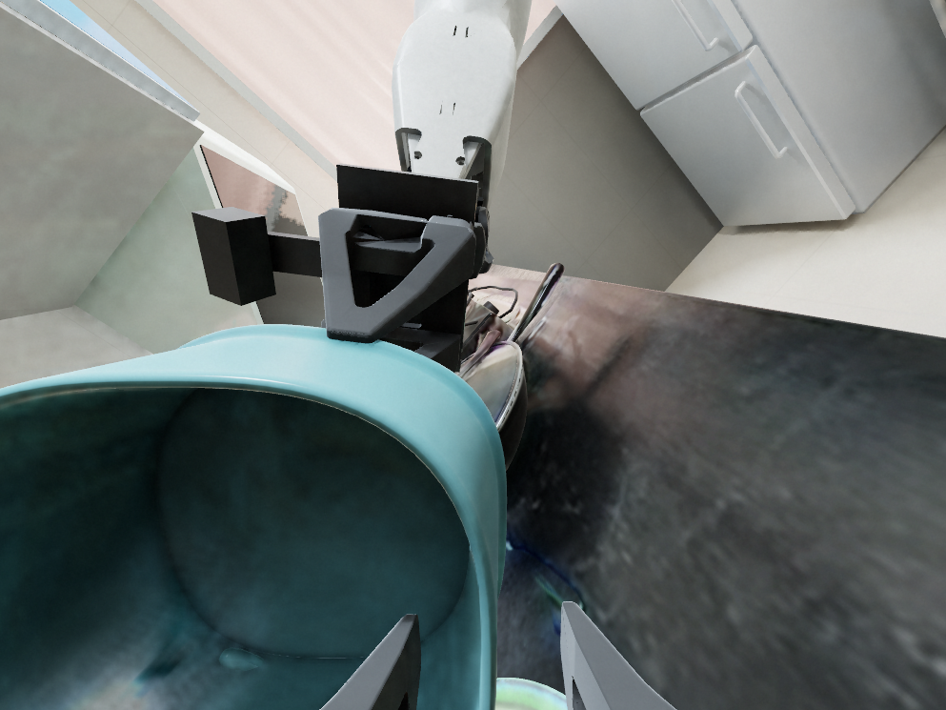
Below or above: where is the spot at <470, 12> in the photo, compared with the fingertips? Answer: above
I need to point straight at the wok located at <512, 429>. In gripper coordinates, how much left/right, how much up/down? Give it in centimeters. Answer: right 2.4 and down 11.8
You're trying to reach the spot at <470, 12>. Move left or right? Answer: left
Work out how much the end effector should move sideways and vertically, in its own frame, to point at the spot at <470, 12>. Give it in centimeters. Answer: left 1.8 and up 26.4
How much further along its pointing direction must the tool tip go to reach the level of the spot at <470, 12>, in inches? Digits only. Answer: 12.6
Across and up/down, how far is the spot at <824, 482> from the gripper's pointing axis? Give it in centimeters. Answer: right 21.9 and down 5.9
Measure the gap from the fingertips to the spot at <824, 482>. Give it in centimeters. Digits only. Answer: 29.1
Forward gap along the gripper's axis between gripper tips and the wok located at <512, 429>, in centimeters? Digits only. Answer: 42.2
